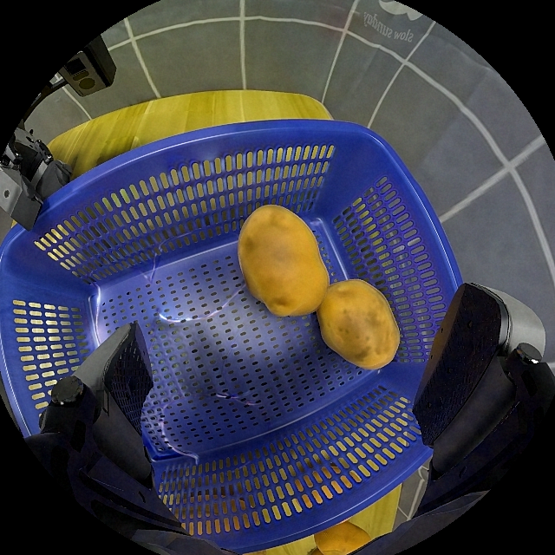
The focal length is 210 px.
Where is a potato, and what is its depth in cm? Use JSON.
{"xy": [270, 257], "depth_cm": 13.1}
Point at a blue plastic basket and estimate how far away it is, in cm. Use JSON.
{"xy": [359, 162], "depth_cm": 15.2}
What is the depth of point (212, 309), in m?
0.179
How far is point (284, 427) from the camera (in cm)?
16.4
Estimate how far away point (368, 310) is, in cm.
14.4
